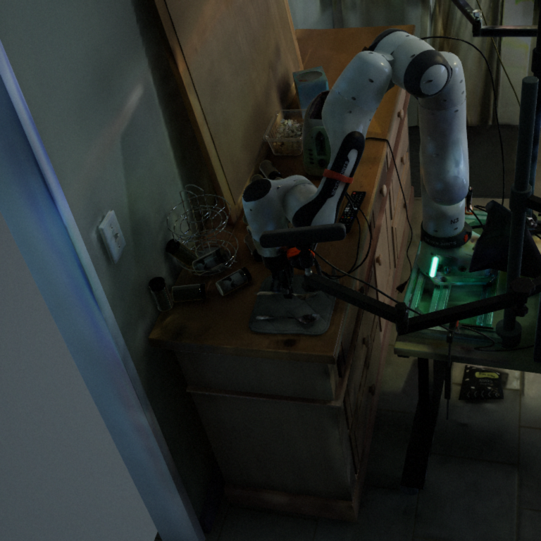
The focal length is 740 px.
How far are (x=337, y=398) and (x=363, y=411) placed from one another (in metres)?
0.423

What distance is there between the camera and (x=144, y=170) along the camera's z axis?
1911 mm

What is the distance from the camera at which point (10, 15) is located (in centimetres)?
134.5

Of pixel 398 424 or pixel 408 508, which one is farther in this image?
pixel 398 424

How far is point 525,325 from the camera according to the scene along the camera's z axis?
1.942 m

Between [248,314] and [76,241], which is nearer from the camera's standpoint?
[76,241]

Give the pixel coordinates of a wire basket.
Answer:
(201, 252)

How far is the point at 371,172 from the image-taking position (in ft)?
7.612

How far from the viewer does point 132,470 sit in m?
2.185

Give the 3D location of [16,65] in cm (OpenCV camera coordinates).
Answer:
(-46.9, -37.9, 136.6)

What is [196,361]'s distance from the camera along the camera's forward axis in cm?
205.6

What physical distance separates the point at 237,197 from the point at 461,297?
2.377 feet

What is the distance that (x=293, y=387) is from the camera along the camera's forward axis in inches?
79.86

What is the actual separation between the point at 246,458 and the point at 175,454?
0.856 feet

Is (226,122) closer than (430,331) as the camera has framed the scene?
No

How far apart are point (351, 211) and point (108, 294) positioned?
30.52 inches

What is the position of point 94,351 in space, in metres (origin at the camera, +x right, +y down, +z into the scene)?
(-0.429, 0.197, 1.807)

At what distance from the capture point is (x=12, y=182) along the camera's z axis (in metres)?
1.473
